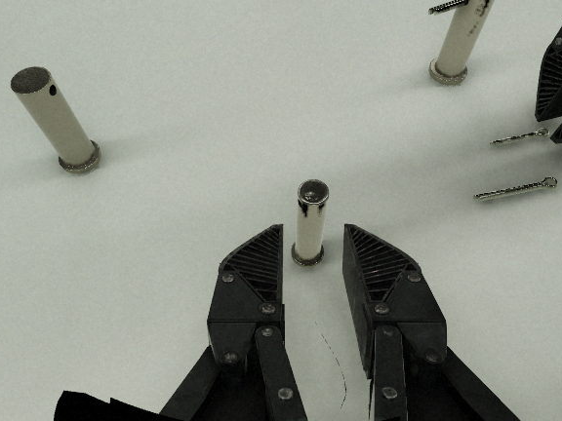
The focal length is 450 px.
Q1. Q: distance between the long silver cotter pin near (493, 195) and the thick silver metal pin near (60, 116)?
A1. ~246 millimetres

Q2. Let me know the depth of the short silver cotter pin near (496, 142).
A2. ~280 millimetres

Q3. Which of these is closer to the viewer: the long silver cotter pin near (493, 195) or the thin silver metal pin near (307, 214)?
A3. the thin silver metal pin

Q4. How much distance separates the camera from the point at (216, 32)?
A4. ~339 millimetres

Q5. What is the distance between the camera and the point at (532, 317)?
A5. ~227 millimetres

